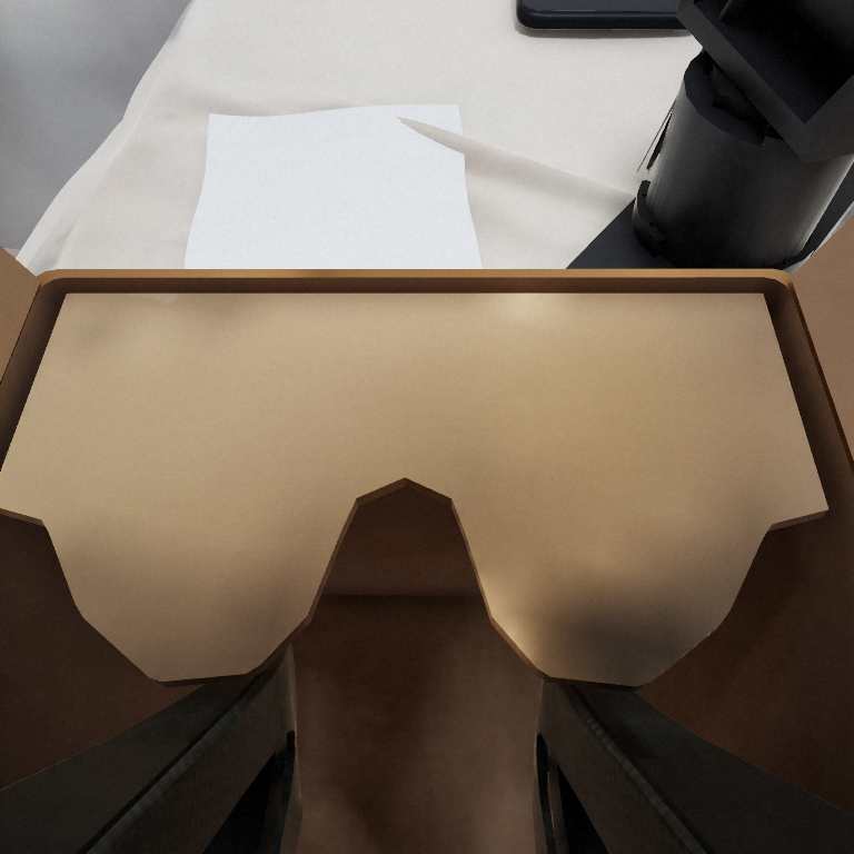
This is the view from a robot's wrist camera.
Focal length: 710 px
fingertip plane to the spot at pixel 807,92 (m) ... 0.148
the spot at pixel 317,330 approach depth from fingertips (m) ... 0.015
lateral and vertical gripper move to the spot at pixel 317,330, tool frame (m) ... left: 0.013 and up: 0.047
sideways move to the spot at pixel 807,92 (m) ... right: 0.114
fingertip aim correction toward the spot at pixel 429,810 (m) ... right: 0.003 and down: 0.087
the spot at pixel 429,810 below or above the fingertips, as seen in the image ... below
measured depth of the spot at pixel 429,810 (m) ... 0.186
